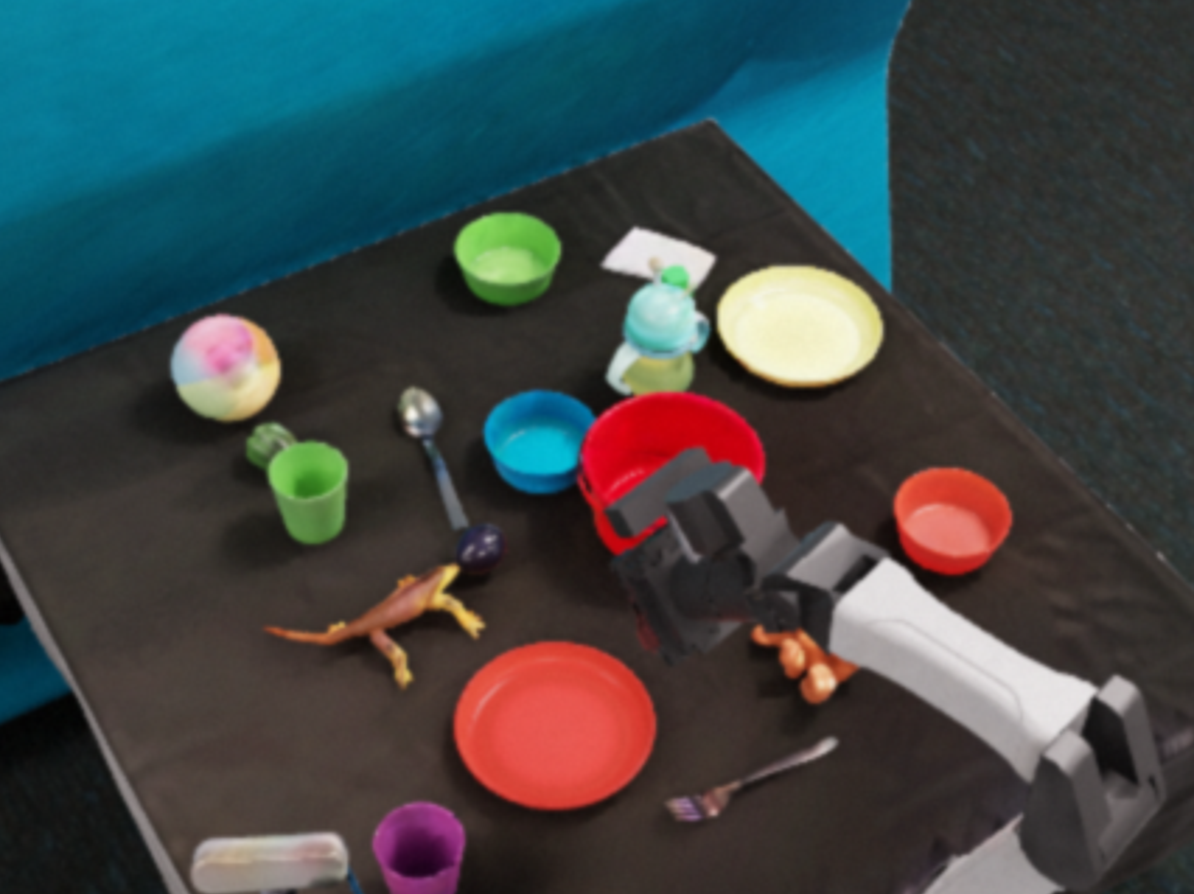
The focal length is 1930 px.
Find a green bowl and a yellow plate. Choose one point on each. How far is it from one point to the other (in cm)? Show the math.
Green bowl: at (517, 253), depth ~ 219.8 cm
Yellow plate: at (822, 306), depth ~ 217.4 cm
Offset across the image ~ 35.2 cm
Depth offset = 219.8 - 217.4 = 2.4 cm
Straight-line distance = sqrt(offset across the image**2 + depth offset**2) = sqrt(35.2**2 + 2.4**2) = 35.3 cm
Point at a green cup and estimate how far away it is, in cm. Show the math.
Pixel: (323, 472)
Edge pixels: (308, 442), (308, 542)
Size in pixels = 542 - 442 = 100 px
Actual size ~ 9.9 cm
Depth = focal length * actual size / size in pixels = 1930 * 9.9 / 100 = 191.1 cm
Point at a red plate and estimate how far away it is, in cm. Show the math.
Pixel: (598, 718)
Edge pixels: (454, 725), (655, 725)
Size in pixels = 655 - 454 = 201 px
Actual size ~ 18.6 cm
Depth = focal length * actual size / size in pixels = 1930 * 18.6 / 201 = 178.6 cm
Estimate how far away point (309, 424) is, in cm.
201.9
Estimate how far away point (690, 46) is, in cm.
227.1
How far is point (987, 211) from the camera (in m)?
3.156
